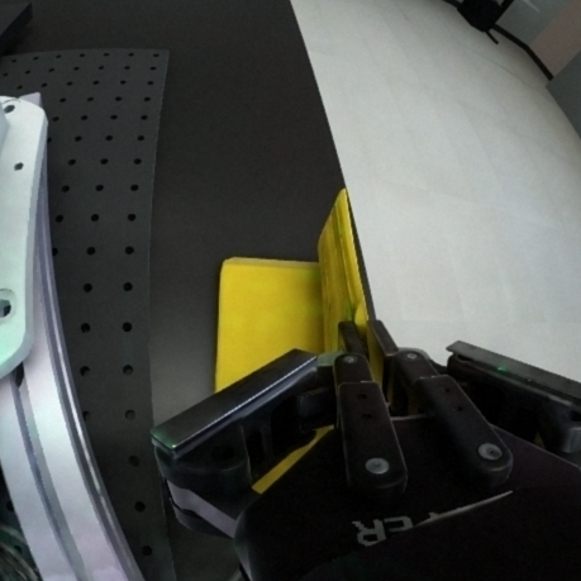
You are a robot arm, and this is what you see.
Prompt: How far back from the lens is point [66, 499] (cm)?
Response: Approximately 12.3 centimetres.

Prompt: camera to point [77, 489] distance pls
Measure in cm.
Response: Approximately 12.6 centimetres.

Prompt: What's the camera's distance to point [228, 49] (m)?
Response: Approximately 0.363 metres.

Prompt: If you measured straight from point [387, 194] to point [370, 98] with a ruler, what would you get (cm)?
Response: Approximately 65.1 centimetres.

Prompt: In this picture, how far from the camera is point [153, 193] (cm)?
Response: Approximately 25.8 centimetres.

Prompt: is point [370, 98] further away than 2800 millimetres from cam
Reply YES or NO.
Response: NO.

